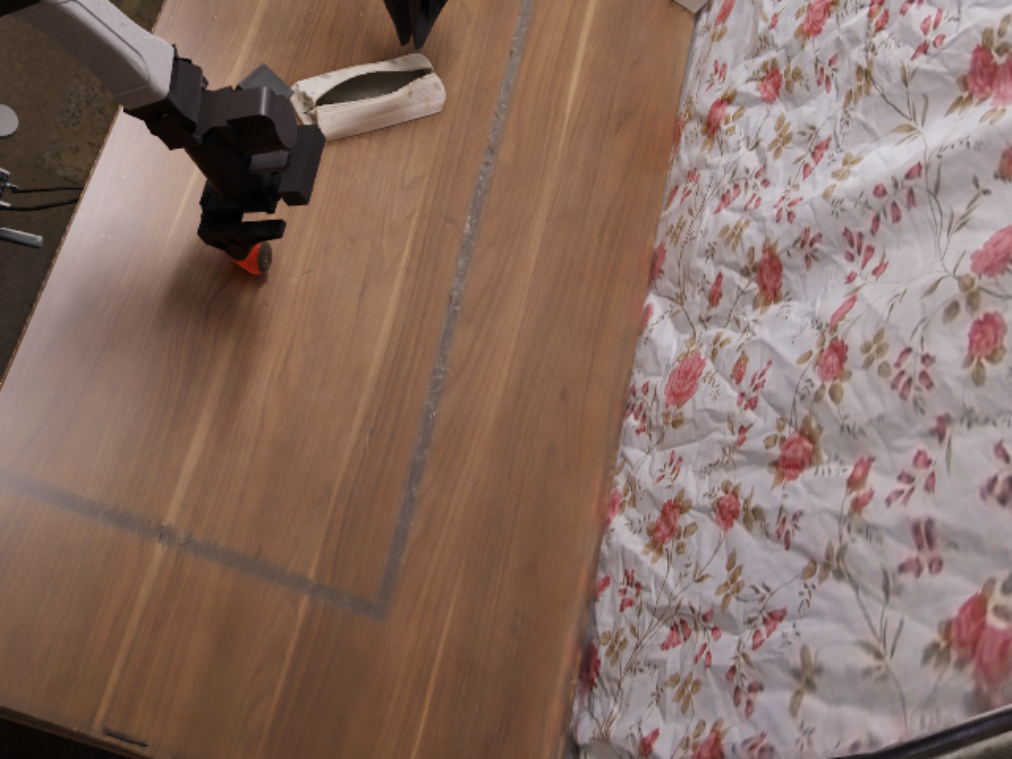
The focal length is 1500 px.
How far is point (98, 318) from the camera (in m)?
1.70
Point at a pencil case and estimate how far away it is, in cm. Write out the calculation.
Pixel: (405, 94)
Endpoints: (359, 64), (376, 131)
Size in the image = √((376 - 359)² + (131 - 64)²) = 69 px
Physical size ≈ 8.8 cm
Distance from the camera = focal length × physical size / size in the image = 1500 × 8.8 / 69 = 191.3 cm
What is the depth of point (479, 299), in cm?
195.0
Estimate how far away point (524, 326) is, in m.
1.97
